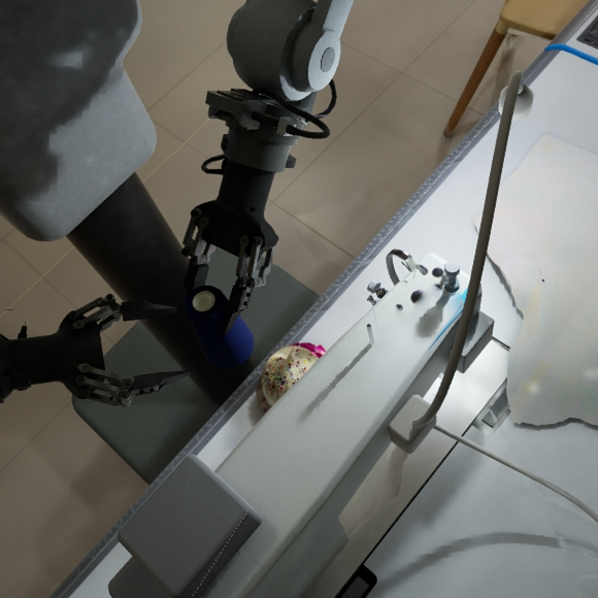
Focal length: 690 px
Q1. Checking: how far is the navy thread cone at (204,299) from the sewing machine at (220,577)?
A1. A straight line from the navy thread cone at (204,299) to the sewing machine at (220,577) would be 10.9 inches long.

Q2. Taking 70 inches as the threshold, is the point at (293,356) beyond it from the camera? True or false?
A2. false

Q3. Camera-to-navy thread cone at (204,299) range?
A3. The navy thread cone at (204,299) is at a depth of 28.8 inches.

